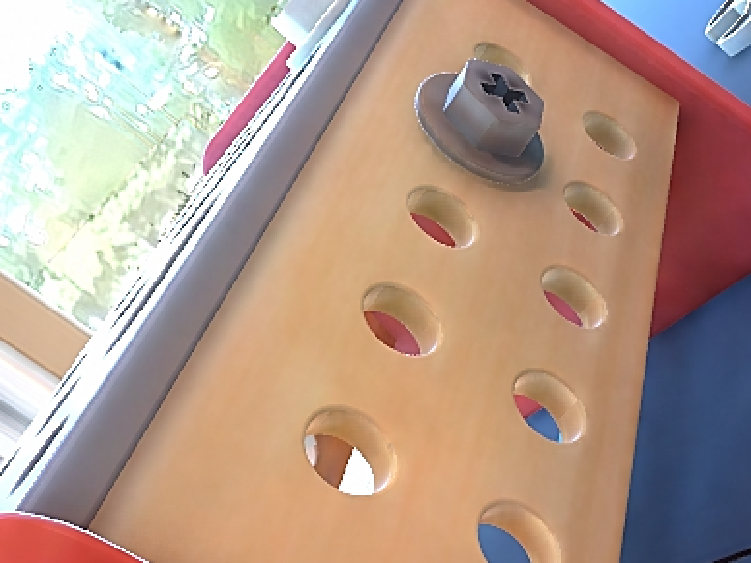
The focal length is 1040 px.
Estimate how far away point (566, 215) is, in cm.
24.3
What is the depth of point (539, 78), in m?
0.274
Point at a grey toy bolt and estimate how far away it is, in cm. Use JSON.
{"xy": [455, 113], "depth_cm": 23.4}
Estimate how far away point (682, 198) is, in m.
0.327
